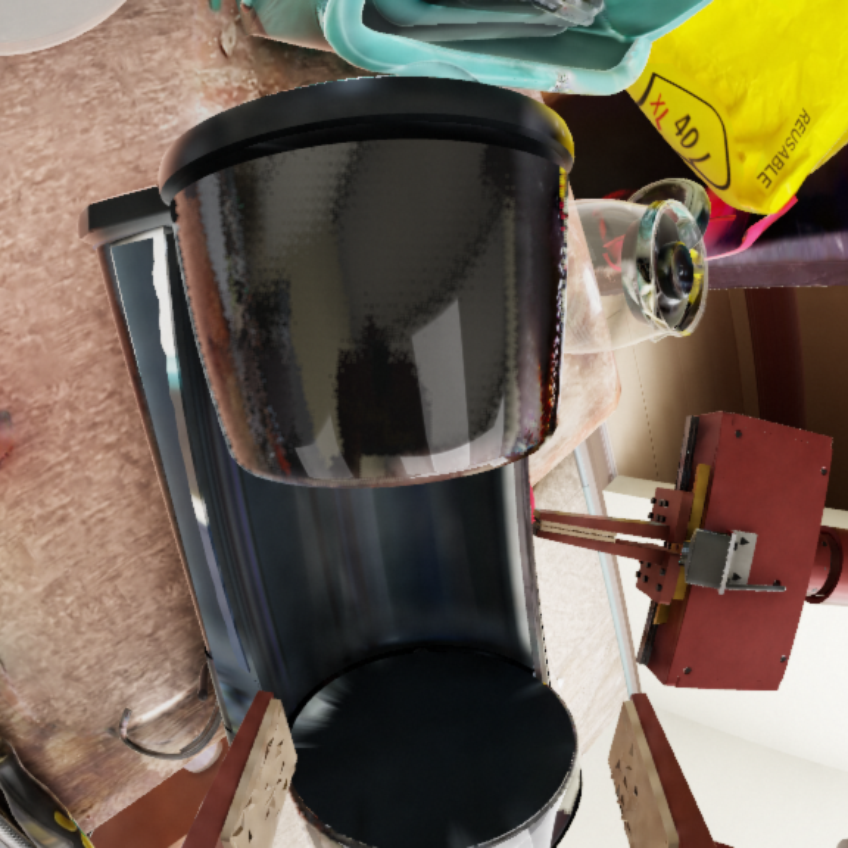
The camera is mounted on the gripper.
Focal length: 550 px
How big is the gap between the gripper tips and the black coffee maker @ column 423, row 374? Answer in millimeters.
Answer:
Around 83 mm, I'd say.
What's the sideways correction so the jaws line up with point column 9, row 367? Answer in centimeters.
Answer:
Should be 21.9 cm left.
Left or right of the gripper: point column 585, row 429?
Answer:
Right, that's it.
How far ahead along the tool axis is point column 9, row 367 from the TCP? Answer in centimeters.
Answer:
That'd be 12.0 cm.
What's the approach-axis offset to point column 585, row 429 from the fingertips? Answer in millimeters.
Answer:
Roughly 402 mm ahead of the tips.
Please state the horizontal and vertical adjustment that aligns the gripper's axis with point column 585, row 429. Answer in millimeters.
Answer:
It's 120 mm right and 56 mm down.
